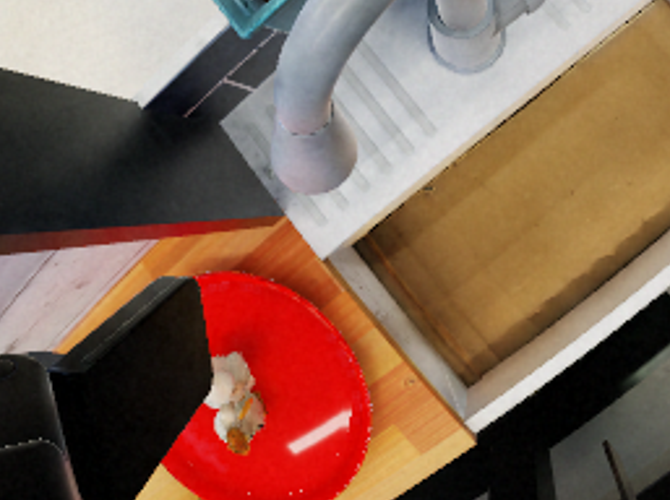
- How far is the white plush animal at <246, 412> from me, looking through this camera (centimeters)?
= 38.0
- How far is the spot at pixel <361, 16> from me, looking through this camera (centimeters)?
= 16.0
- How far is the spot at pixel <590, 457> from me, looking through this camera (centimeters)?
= 91.7
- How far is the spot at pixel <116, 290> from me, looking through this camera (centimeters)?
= 44.4
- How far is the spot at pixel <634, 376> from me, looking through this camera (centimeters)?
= 84.8
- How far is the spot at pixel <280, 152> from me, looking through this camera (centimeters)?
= 22.9
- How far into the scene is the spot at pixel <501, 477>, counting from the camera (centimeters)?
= 78.3
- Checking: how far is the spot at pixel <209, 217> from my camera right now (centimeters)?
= 30.1
